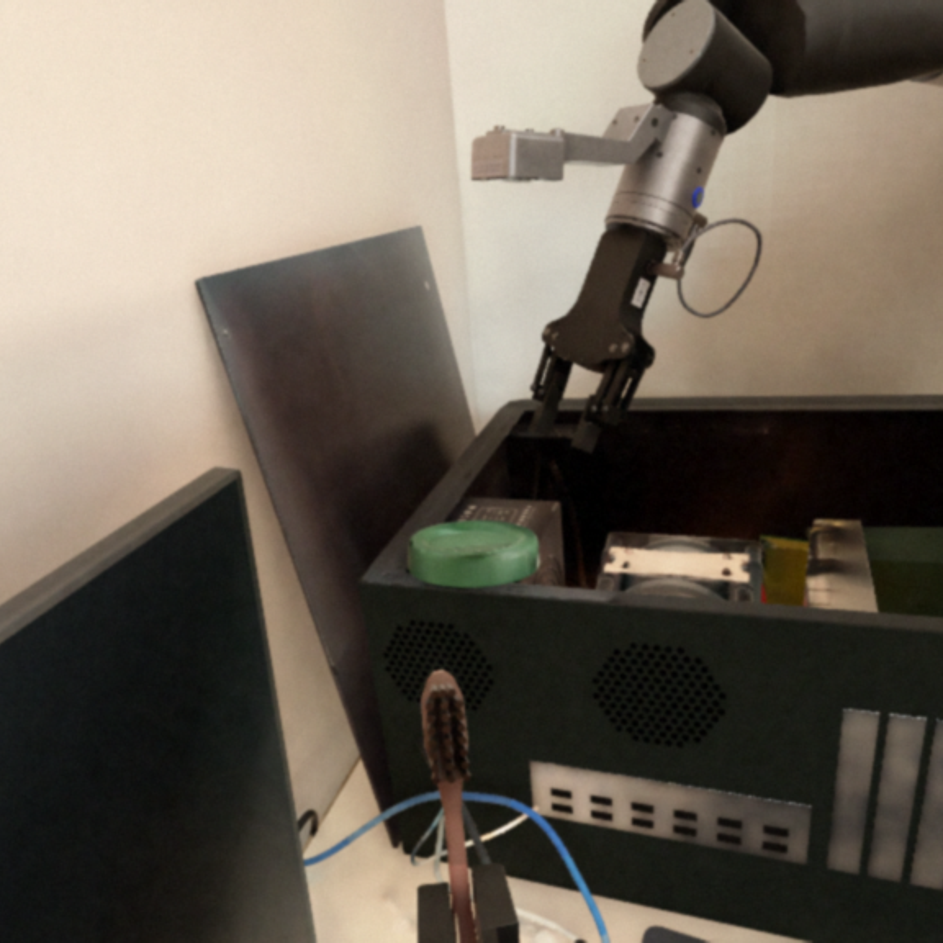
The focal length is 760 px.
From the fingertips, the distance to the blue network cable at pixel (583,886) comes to 29.6 cm.
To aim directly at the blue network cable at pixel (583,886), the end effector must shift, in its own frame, down.
